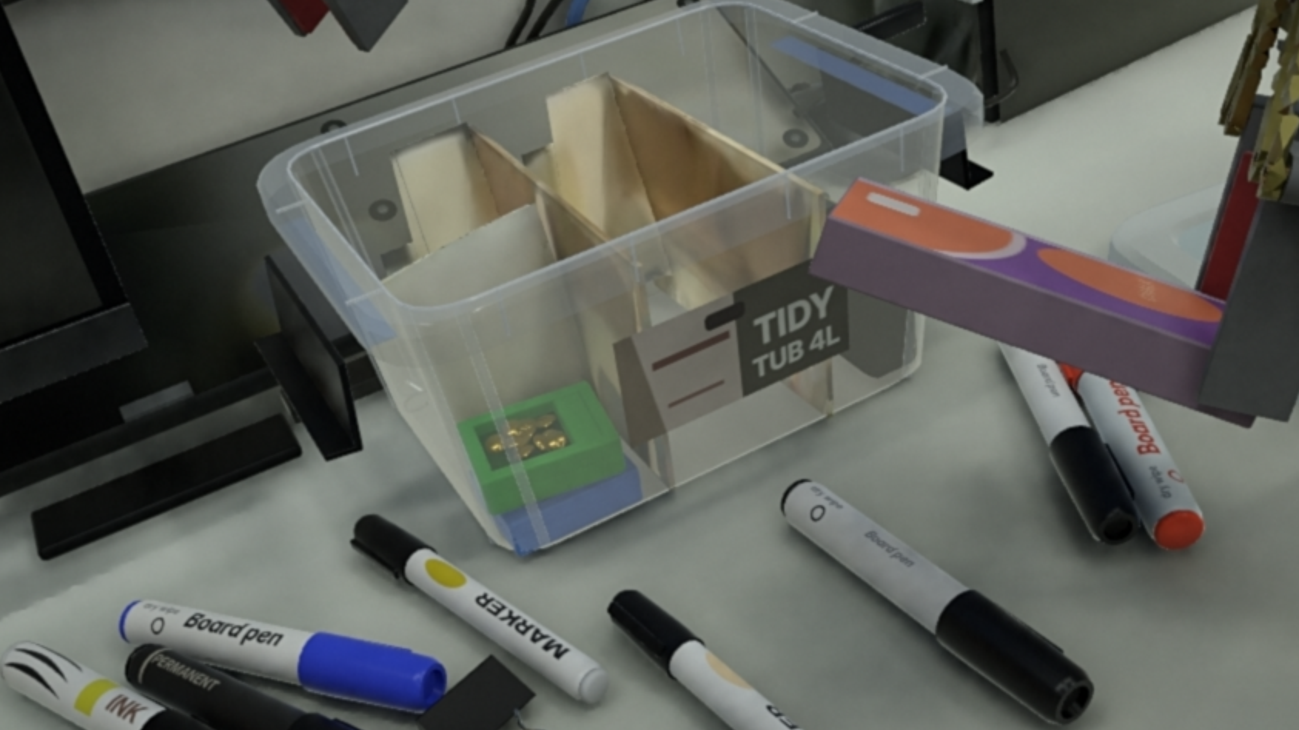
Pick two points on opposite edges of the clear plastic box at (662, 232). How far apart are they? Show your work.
Physical size: about 23.5 cm
Edge pixels: (374, 368), (975, 86)
Size in pixels = sqrt((975 - 374)^2 + (368 - 86)^2) = 664 px
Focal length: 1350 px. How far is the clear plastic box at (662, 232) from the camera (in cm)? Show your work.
Depth = focal length * physical size / size in pixels = 1350 * 23.5 / 664 = 47.8 cm
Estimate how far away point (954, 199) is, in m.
0.666
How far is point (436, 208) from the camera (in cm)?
57.7
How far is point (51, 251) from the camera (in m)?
0.474
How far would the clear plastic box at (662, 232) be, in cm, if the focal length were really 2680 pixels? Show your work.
Depth = focal length * physical size / size in pixels = 2680 * 23.5 / 664 = 94.8 cm
